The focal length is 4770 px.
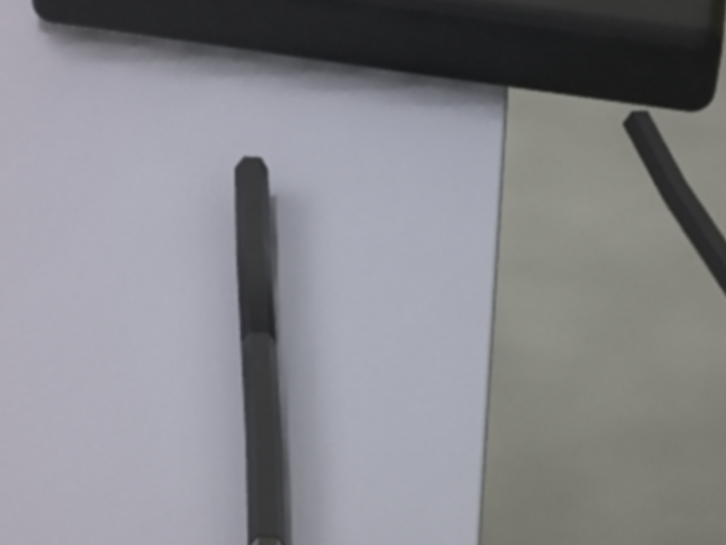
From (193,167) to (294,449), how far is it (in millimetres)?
56

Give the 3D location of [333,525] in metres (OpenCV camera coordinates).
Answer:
(-0.003, 0.027, 0.510)

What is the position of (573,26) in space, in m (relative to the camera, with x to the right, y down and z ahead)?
(0.026, -0.030, 0.578)

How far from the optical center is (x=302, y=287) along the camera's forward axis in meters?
0.546

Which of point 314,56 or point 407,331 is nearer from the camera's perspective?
point 407,331

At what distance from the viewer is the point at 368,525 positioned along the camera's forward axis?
0.510 meters

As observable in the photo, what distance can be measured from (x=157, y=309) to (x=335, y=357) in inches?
0.84

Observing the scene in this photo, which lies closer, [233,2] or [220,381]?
[220,381]

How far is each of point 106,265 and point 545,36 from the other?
0.067 meters

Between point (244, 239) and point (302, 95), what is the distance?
39mm

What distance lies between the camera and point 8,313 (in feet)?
1.760

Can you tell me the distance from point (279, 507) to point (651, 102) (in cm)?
10.0

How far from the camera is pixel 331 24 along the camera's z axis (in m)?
0.581

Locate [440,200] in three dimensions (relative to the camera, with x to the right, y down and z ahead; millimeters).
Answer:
(9, -9, 564)

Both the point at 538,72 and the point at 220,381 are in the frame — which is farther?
the point at 538,72

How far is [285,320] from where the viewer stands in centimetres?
54.0

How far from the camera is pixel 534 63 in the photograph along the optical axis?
1.906 feet

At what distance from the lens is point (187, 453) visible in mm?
518

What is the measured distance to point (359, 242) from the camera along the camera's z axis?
0.555 metres

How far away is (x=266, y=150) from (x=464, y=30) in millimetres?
30

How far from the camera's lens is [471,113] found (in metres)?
0.580
